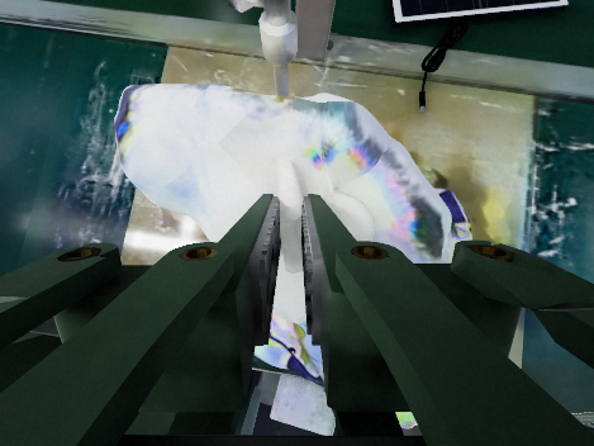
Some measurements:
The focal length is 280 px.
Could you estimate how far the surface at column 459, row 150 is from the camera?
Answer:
about 32.7 cm
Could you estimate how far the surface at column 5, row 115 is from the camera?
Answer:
about 33.1 cm
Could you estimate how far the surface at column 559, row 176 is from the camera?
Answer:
about 32.6 cm
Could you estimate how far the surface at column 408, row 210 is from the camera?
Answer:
about 10.8 cm
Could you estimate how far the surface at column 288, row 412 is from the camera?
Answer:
about 53.5 cm
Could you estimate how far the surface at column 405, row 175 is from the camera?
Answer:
about 10.7 cm
